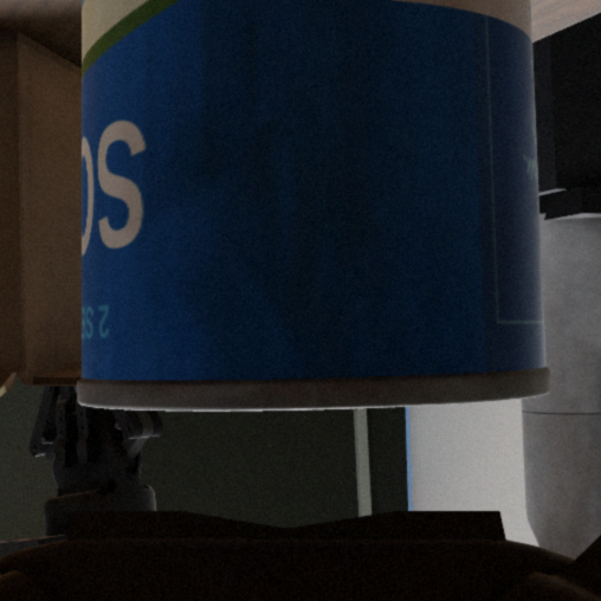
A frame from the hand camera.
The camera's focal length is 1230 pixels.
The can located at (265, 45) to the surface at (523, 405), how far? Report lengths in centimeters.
~78.2 cm.
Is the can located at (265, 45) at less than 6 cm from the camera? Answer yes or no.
No.
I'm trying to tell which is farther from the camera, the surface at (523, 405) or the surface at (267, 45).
The surface at (523, 405).
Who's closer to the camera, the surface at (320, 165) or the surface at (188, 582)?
The surface at (188, 582).
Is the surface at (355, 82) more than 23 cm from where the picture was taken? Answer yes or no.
No.
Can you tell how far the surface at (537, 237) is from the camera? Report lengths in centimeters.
~16.6 cm.
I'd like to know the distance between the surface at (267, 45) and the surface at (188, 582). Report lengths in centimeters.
~7.9 cm.
